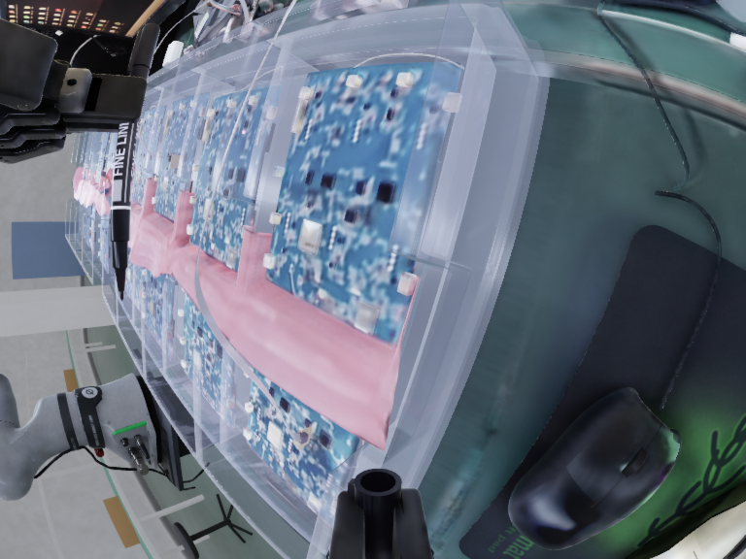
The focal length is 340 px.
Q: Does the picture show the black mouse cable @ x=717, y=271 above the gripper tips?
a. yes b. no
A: a
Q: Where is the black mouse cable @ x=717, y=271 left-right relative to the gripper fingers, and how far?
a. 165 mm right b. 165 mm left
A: a
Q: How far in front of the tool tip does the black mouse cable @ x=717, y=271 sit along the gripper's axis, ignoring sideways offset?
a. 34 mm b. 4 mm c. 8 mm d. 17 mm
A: a
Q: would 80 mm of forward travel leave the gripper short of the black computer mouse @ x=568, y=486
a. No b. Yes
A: a
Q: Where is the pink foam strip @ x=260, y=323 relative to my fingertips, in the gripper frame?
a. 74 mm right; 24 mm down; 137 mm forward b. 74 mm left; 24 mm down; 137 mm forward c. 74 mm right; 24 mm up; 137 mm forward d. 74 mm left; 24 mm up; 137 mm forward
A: d
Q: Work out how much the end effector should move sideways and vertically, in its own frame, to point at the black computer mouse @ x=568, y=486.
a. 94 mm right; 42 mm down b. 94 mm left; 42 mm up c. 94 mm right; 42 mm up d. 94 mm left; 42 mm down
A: a
